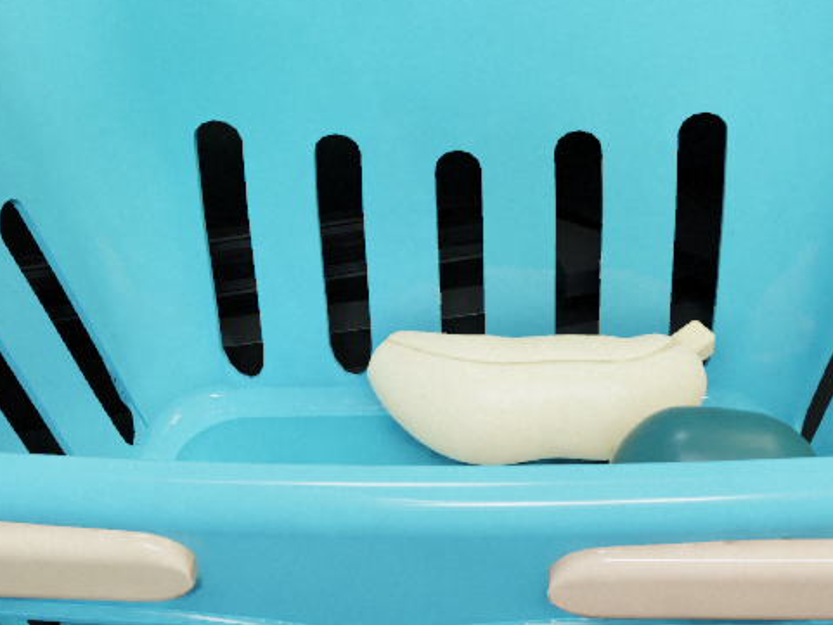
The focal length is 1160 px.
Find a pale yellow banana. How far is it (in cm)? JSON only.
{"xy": [489, 383], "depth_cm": 29.9}
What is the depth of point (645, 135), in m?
0.305
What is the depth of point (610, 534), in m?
0.146
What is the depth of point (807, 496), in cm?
14.6
